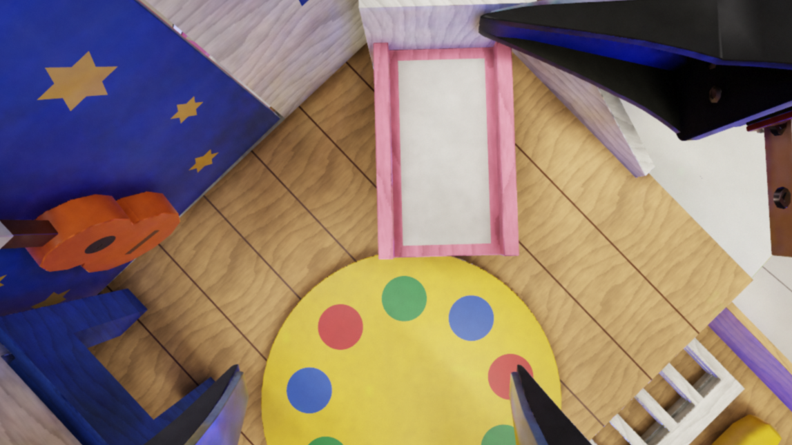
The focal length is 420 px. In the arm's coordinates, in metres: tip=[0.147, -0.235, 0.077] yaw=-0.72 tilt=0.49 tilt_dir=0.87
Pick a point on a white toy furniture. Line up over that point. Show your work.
White toy furniture: pixel (404, 10)
Spot straight below the gripper: (393, 308)
Error right in the image ~ 0.007 m
Error up in the image ~ 0.098 m
Image right, in the arm's axes = (cos(yaw), sin(yaw)) = (cos(-0.72), sin(-0.72)) = (0.752, -0.659)
Image up, in the arm's axes = (-sin(yaw), cos(yaw)) = (0.659, 0.752)
Move = error right * image right + error up * image up = 0.007 * (0.752, -0.659) + 0.098 * (0.659, 0.752) = (0.070, 0.069) m
Goal = tip + move = (0.147, -0.235) + (0.070, 0.069) = (0.217, -0.166) m
Distance to move = sqrt(0.070**2 + 0.069**2) = 0.098 m
Lined up before moving (within 0.02 m)? 0.098 >= 0.02, so no
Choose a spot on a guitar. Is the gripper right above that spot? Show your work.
Guitar: pixel (56, 241)
Spot straight below the gripper: (393, 308)
Error right in the image ~ -0.090 m
Error up in the image ~ 0.034 m
Image right, in the arm's axes = (cos(yaw), sin(yaw)) = (cos(-0.72), sin(-0.72)) = (0.752, -0.659)
Image up, in the arm's axes = (-sin(yaw), cos(yaw)) = (0.659, 0.752)
Move = error right * image right + error up * image up = -0.090 * (0.752, -0.659) + 0.034 * (0.659, 0.752) = (-0.045, 0.085) m
Goal = tip + move = (0.147, -0.235) + (-0.045, 0.085) = (0.102, -0.150) m
Distance to move = sqrt((-0.045)**2 + 0.085**2) = 0.096 m
Lined up (within 0.02 m)? 0.096 >= 0.02, so no
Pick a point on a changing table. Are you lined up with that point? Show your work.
Changing table: pixel (470, 163)
Spot straight below the gripper: (393, 308)
Error right in the image ~ 0.029 m
Error up in the image ~ 0.058 m
Image right, in the arm's axes = (cos(yaw), sin(yaw)) = (cos(-0.72), sin(-0.72)) = (0.752, -0.659)
Image up, in the arm's axes = (-sin(yaw), cos(yaw)) = (0.659, 0.752)
Move = error right * image right + error up * image up = 0.029 * (0.752, -0.659) + 0.058 * (0.659, 0.752) = (0.060, 0.025) m
Goal = tip + move = (0.147, -0.235) + (0.060, 0.025) = (0.207, -0.210) m
Distance to move = sqrt(0.060**2 + 0.025**2) = 0.065 m
Lined up (within 0.02 m)? 0.065 >= 0.02, so no
